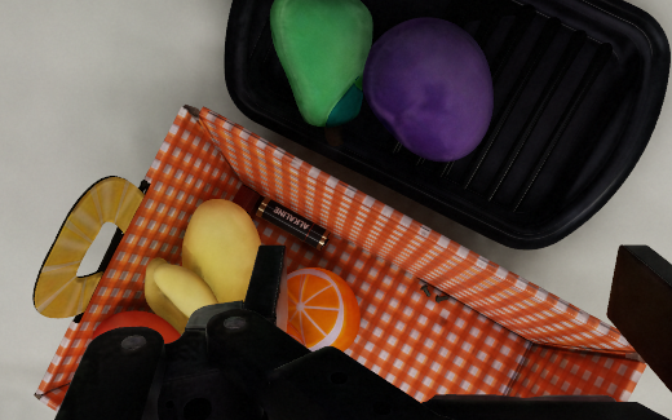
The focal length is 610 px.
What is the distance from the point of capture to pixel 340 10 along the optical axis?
1.083ft

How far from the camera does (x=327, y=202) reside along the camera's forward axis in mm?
336

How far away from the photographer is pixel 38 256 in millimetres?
435

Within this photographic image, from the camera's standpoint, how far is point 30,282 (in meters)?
0.439

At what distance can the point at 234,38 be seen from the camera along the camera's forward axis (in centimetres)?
36.4

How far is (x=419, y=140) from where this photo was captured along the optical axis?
34.2 cm

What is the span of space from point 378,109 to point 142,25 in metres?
0.173

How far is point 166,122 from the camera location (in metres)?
0.409

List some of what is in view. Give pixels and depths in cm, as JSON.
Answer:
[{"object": "green pear", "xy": [314, 45], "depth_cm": 33.2}, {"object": "purple fruit", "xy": [421, 61], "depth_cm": 32.3}]

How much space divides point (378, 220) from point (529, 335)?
0.422 feet

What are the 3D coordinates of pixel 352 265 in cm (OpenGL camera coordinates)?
(0.9, -3.5, -39.8)

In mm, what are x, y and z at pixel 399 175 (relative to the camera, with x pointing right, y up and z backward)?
(38, 22, -375)

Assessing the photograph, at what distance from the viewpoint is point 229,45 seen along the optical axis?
36.6 centimetres
